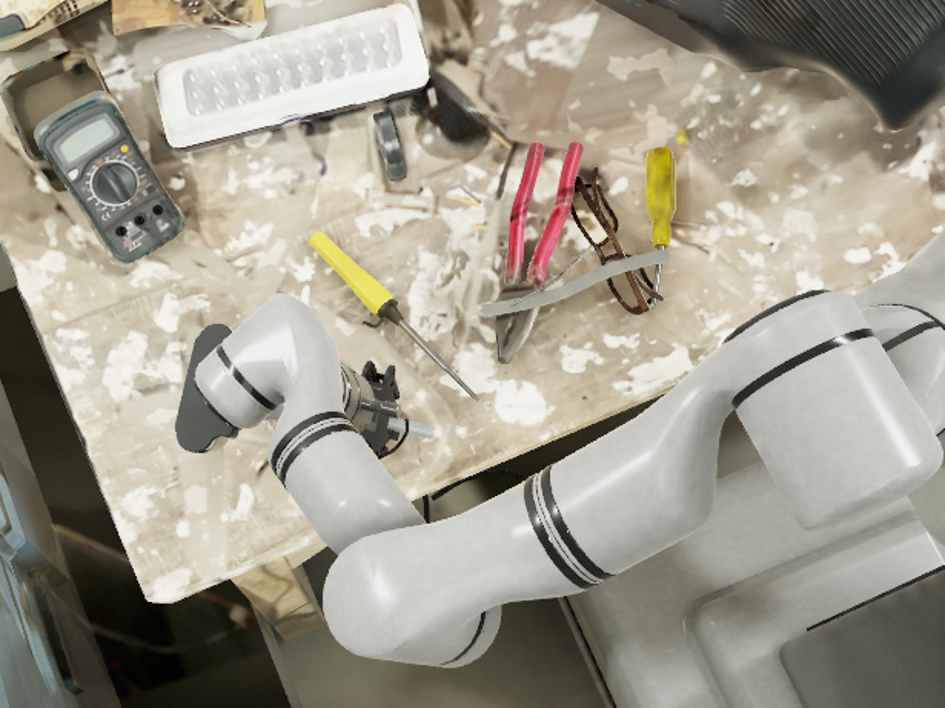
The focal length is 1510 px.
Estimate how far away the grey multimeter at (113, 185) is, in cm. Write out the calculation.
Real size ≈ 15.4 cm
Endpoints: (66, 106), (153, 251)
Apparent size = √((153 - 66)² + (251 - 106)²) = 169 px
Depth = focal length · real size / apparent size = 1510 · 15.4 / 169 = 137.6 cm
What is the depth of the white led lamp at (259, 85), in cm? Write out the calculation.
Real size ≈ 25.0 cm
Endpoints: (159, 112), (420, 44)
Apparent size = √((420 - 159)² + (112 - 44)²) = 270 px
Depth = focal length · real size / apparent size = 1510 · 25.0 / 270 = 139.8 cm
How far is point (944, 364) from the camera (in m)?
0.82
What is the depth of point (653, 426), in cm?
80.1
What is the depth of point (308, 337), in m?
0.97
